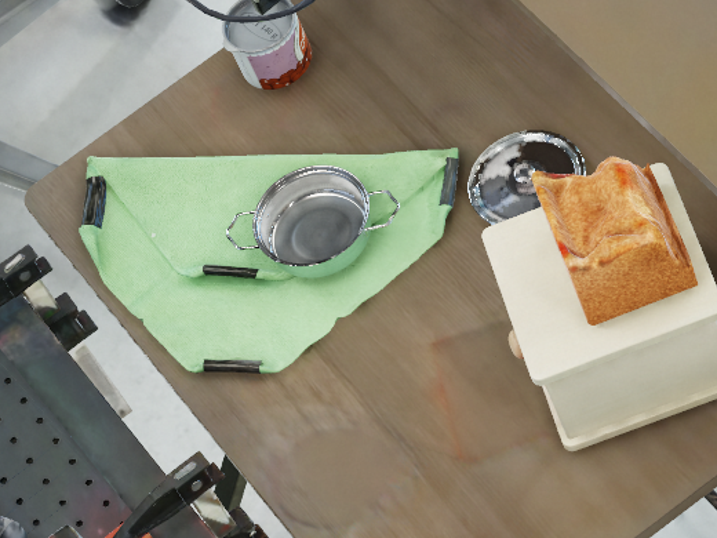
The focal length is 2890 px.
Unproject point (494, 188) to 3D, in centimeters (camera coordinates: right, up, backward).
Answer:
(11.1, 6.6, -235.4)

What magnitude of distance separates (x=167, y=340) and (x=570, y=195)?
15.97 inches

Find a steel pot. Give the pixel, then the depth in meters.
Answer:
[319, 235], 2.370 meters

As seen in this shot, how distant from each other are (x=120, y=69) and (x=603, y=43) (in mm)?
1323

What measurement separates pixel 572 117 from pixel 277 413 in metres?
0.348

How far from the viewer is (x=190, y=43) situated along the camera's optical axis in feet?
11.385

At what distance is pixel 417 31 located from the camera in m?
2.469

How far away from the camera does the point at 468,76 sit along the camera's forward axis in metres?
2.427

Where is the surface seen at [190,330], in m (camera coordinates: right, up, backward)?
(-0.137, -0.050, -2.357)

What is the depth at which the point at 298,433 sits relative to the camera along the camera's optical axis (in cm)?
227.7

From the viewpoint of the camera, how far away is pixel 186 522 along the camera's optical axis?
218.2cm

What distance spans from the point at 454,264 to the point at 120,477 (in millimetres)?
325

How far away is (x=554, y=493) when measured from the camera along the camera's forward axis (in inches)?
86.08

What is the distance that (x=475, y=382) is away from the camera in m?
2.259

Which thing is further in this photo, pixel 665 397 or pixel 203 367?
pixel 203 367

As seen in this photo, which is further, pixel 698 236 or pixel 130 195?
pixel 130 195

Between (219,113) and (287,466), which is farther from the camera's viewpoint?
(219,113)

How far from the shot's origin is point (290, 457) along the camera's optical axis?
2.268 m
